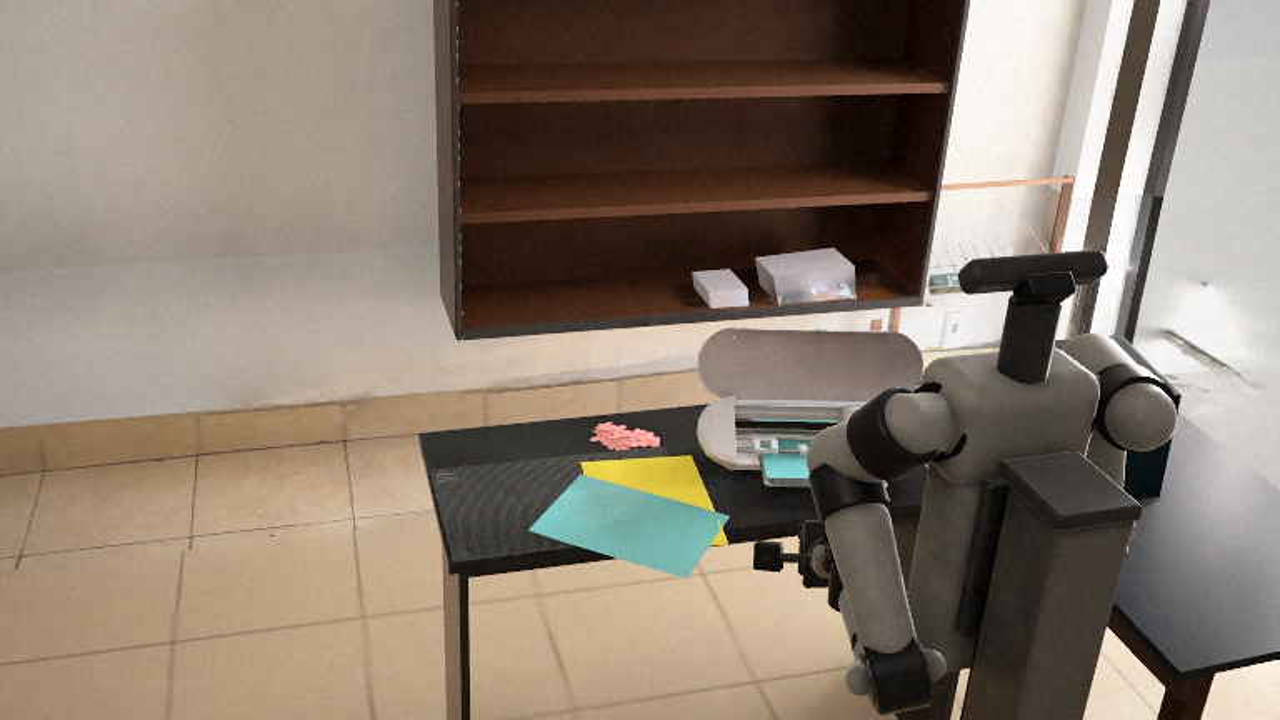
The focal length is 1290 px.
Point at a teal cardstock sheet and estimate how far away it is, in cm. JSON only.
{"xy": [675, 527], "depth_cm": 222.9}
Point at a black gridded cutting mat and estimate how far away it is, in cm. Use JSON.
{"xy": [484, 507], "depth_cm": 226.2}
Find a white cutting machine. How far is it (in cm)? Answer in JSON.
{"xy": [830, 359], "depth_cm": 244.6}
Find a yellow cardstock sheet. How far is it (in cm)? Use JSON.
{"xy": [654, 479], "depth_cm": 237.2}
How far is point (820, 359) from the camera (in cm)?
244.6
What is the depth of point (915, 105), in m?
3.802
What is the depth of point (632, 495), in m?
2.314
